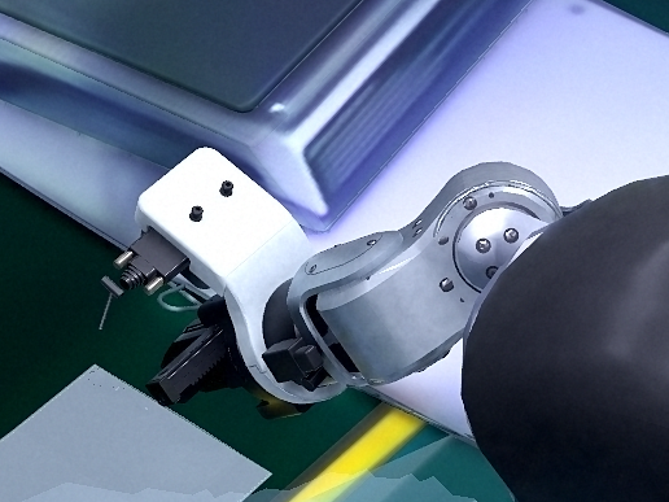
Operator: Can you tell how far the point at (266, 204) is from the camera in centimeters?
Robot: Estimated at 107 cm.
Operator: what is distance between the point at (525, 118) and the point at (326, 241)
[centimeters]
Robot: They're about 16 cm apart.
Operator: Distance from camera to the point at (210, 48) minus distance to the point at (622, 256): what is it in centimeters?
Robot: Just about 74 cm.
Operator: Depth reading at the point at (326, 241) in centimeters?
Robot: It's roughly 133 cm from the lens.
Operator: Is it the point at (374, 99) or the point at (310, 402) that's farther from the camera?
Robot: My answer is the point at (374, 99).
